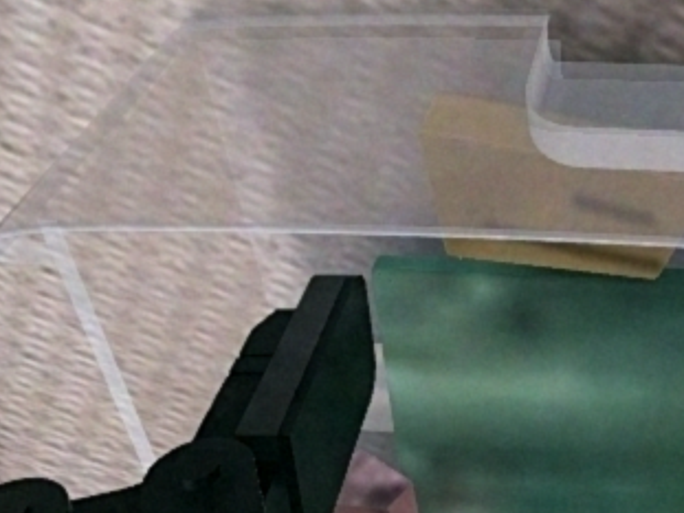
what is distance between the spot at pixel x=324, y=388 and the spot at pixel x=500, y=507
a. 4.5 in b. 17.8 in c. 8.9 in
a
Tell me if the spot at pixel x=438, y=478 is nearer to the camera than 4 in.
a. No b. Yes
a
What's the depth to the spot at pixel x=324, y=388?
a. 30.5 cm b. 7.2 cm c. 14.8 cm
c
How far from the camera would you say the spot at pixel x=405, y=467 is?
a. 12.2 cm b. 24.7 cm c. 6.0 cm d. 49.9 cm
b
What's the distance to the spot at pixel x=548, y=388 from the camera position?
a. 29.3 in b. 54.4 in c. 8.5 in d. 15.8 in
c
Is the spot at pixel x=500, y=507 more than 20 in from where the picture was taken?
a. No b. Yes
a
